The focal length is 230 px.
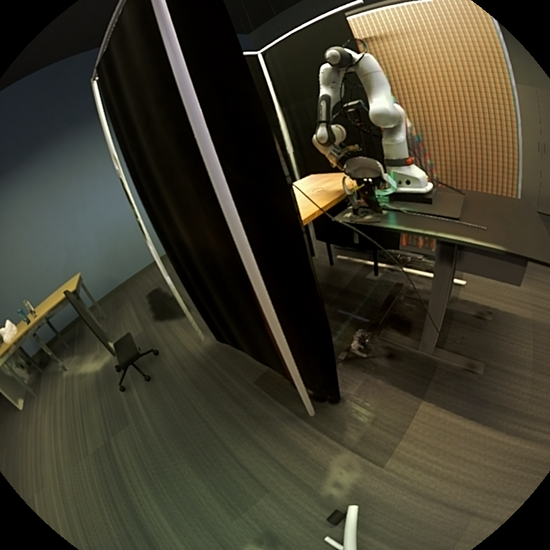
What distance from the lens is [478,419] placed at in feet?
2.21

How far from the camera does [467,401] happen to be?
77.9 cm

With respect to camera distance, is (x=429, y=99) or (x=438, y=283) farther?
(x=429, y=99)

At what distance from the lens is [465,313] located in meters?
1.12

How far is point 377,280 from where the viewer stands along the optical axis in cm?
180.6

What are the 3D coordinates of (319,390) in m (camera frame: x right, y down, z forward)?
(0.234, 0.615, 1.120)

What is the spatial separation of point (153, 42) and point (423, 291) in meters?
2.09

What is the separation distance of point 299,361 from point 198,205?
0.80 m

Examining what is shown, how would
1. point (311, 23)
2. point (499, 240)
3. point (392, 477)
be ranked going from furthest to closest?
point (311, 23) > point (392, 477) > point (499, 240)

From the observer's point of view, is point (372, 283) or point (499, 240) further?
point (372, 283)

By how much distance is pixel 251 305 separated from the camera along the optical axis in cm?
98.3

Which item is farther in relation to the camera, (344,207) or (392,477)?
(344,207)

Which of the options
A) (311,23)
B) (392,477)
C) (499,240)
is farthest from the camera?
(311,23)

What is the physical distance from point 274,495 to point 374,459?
491 millimetres

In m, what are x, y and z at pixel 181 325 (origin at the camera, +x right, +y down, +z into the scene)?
(-0.886, 0.479, 2.053)

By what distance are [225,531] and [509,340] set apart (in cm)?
190.3

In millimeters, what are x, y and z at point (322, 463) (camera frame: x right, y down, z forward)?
(223, 883, 823)

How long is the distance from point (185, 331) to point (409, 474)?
196.9cm

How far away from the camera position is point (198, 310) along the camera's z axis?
155.2cm

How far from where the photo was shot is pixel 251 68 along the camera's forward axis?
1.41 m

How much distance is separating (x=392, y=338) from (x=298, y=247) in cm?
94.4

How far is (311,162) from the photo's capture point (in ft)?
5.83

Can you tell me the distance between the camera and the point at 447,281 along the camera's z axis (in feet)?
2.48
